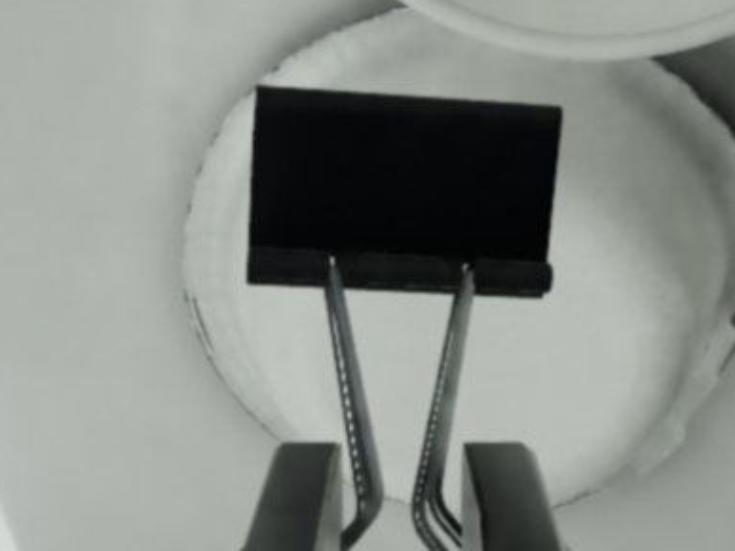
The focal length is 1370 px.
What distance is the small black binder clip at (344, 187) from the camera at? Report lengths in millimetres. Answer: 143 mm.
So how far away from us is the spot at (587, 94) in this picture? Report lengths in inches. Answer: 12.5 in.
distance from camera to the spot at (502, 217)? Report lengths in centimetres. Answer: 14.5 cm.
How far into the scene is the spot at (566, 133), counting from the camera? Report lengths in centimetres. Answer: 30.9 cm.
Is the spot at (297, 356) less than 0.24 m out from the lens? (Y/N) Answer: N.
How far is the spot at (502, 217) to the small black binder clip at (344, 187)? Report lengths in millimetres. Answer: 17 mm.
